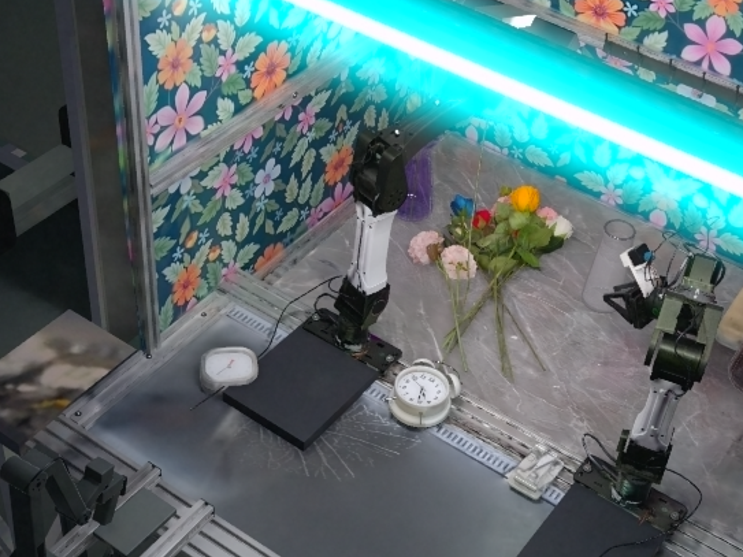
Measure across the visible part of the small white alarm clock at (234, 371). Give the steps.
True size: about 10.7 cm
Opposite edges: (199, 371), (256, 371)
Apparent size = 256 - 199 = 57 px
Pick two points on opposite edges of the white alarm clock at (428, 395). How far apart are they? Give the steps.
True size: about 11.8 cm
Opposite edges: (396, 376), (450, 409)
Apparent size = sqrt((450 - 396)^2 + (409 - 376)^2) = 63 px
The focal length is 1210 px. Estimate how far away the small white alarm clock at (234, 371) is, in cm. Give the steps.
Distance = focal length * true size / apparent size = 1210 * 10.7 / 57 = 227.1 cm
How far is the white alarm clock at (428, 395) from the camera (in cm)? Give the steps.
Distance = focal length * true size / apparent size = 1210 * 11.8 / 63 = 226.6 cm
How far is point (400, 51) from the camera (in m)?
2.552
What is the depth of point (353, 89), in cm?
263.0
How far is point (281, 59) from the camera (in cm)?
233.0
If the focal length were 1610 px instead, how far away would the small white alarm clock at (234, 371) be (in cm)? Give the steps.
Distance = focal length * true size / apparent size = 1610 * 10.7 / 57 = 302.2 cm
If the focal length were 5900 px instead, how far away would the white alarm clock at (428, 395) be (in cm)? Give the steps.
Distance = focal length * true size / apparent size = 5900 * 11.8 / 63 = 1105.1 cm
